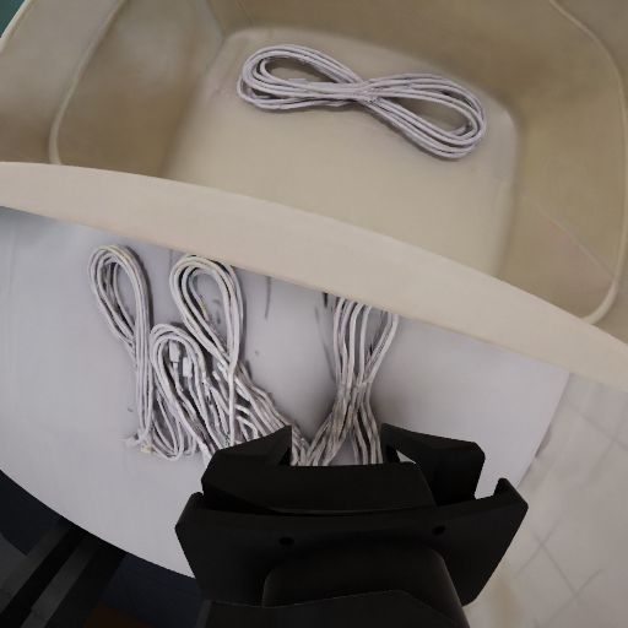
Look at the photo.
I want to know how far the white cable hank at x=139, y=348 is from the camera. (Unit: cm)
21.2 cm
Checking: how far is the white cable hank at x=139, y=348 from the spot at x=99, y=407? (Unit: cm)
9.8 cm
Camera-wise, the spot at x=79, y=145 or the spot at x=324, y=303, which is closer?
the spot at x=79, y=145
